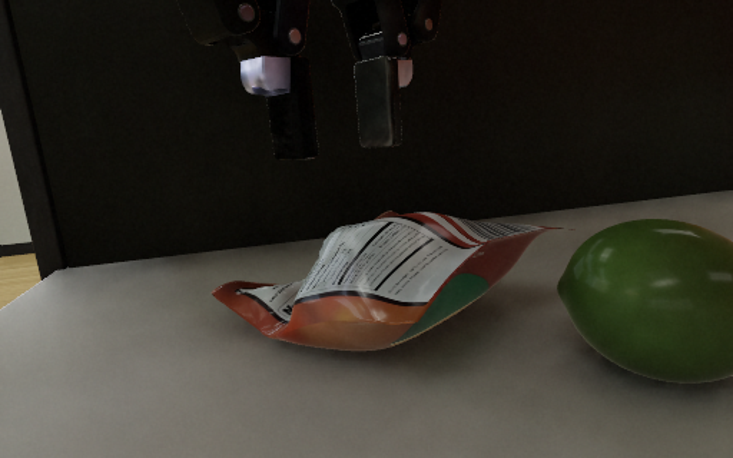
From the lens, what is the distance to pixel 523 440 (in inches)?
6.07

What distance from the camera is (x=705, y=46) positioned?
440mm

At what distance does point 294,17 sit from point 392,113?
0.198 ft

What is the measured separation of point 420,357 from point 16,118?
339 millimetres

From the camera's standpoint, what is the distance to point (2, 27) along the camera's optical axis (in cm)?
35.0

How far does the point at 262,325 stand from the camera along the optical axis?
0.24m

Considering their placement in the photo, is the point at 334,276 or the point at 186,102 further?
the point at 186,102

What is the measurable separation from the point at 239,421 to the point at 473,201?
1.007ft

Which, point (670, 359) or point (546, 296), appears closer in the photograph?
point (670, 359)

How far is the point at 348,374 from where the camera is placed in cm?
20.1

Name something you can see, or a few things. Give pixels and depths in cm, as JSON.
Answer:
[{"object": "green lime", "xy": [642, 296], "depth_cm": 15.9}]

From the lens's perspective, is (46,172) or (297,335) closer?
(297,335)

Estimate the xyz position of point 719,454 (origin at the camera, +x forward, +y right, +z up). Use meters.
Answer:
(0.142, 0.098, -0.063)

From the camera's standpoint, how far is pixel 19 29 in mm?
353

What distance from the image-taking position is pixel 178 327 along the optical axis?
262 millimetres

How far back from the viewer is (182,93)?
38.0cm

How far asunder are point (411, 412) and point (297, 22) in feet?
0.46

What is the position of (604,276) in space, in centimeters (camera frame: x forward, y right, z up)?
(16.8, 7.9, -1.6)
